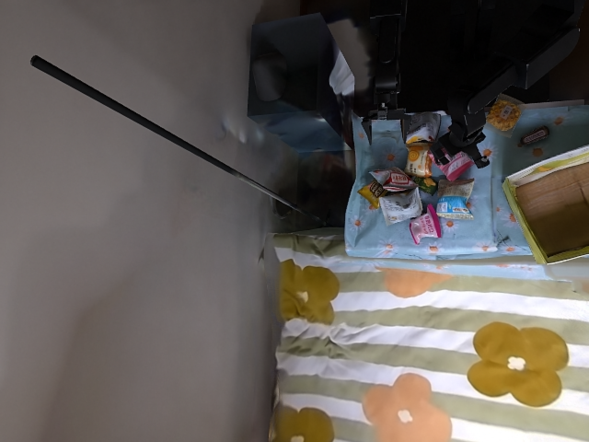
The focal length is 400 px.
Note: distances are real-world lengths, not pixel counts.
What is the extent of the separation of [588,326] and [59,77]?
1529mm

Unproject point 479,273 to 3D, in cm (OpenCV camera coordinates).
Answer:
(62.4, 17.5, 133.7)

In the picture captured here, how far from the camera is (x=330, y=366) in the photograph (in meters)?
1.501

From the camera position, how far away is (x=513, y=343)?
1.302m

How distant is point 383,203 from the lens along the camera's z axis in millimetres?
1228

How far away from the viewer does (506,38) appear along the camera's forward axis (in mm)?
1666

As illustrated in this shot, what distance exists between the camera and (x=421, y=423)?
1365 millimetres

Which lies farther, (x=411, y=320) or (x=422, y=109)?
(x=422, y=109)

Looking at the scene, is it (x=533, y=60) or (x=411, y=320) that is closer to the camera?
(x=533, y=60)

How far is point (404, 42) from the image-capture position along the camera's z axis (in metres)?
1.821

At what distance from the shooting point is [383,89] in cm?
115.1

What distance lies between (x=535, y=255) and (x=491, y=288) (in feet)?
0.844

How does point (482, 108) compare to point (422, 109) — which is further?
point (422, 109)

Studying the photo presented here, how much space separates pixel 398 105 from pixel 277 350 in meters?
1.192

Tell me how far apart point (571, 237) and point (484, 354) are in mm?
481

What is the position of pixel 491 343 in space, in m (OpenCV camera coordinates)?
(0.660, 0.411, 1.329)

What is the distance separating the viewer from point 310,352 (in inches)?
59.88

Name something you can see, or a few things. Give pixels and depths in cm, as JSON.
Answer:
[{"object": "pale snack bag", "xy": [410, 203], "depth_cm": 119.5}, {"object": "waffle", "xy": [508, 115], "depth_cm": 117.5}]
